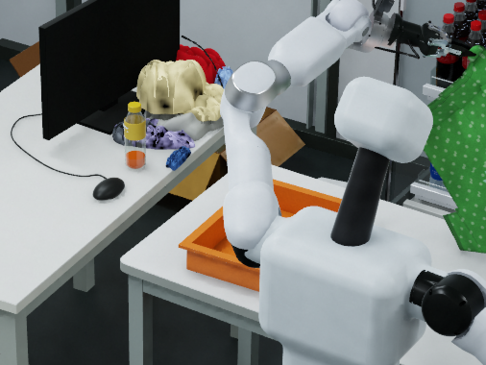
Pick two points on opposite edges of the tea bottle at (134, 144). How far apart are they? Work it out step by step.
Physical span ≈ 17.4 cm
Endpoints: (134, 101), (134, 170)
Span in pixels = 170 - 101 = 69 px
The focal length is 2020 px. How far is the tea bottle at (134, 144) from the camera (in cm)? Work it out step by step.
Distance from the camera = focal length * physical span / span in pixels = 2020 * 17.4 / 69 = 509.4 cm
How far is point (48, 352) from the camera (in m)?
5.62
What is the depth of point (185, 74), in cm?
510.6
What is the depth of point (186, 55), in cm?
536.4
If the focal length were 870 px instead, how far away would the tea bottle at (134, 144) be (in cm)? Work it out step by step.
Distance from the camera = focal length * physical span / span in pixels = 870 * 17.4 / 69 = 219.4 cm
